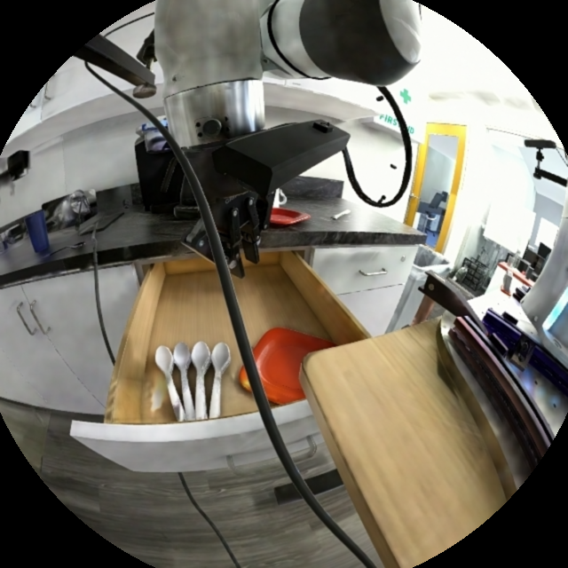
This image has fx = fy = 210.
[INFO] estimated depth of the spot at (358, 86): 55 centimetres.
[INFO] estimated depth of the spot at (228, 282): 6 centimetres.
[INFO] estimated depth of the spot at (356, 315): 74 centimetres.
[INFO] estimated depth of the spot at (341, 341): 38 centimetres.
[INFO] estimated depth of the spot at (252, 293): 52 centimetres.
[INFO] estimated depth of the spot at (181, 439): 14 centimetres.
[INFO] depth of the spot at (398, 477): 8 centimetres.
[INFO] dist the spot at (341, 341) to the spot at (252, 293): 25 centimetres.
